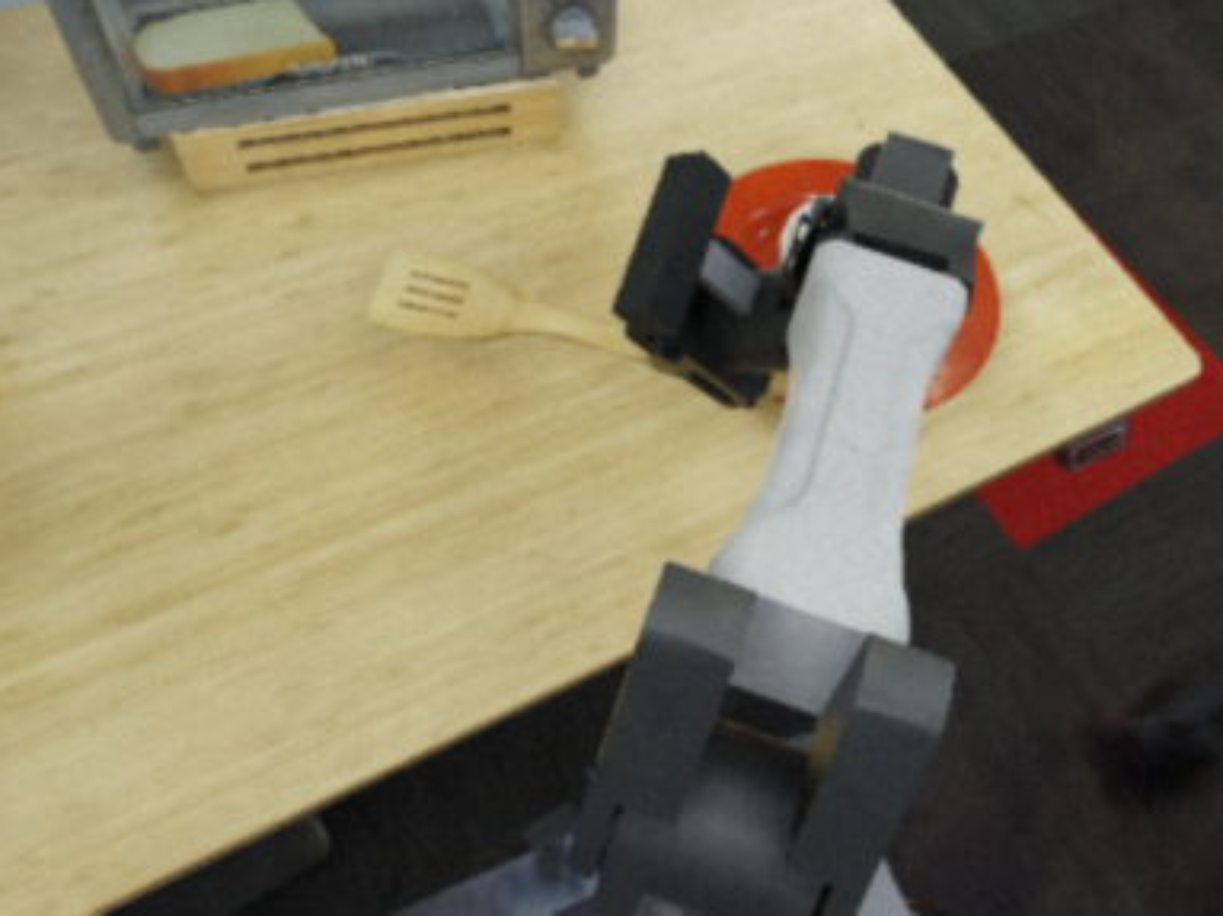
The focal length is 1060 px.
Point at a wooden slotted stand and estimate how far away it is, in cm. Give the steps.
Location: (384, 132)
Edge pixels: (182, 162), (561, 104)
Span in the image = √((561 − 182)² + (162 − 104)²) = 383 px
True span ≈ 29.7 cm
Distance = focal length × true span / span in the image = 1060 × 29.7 / 383 = 82.2 cm
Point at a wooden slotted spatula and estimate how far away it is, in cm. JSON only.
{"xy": [483, 320], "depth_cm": 72.2}
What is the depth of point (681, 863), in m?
0.33
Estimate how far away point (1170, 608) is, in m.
1.67
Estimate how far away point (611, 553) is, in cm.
72.5
